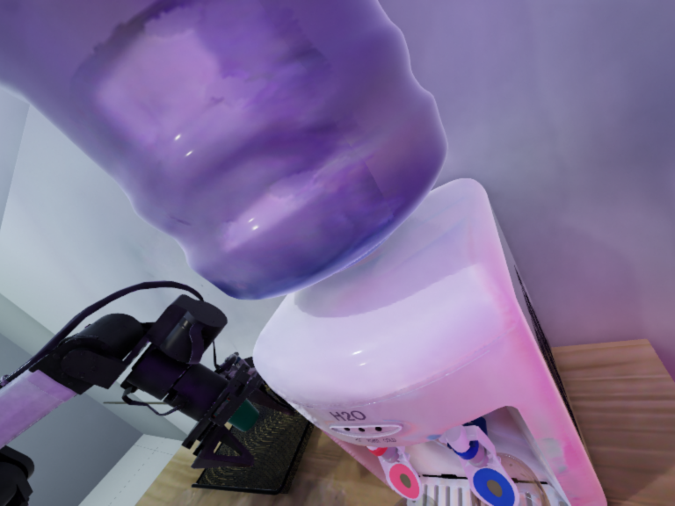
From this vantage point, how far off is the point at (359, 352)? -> Roughly 7.6 inches from the viewpoint.
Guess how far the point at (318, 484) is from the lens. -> Estimated at 20.6 inches.
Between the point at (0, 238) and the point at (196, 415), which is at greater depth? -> Looks like the point at (0, 238).
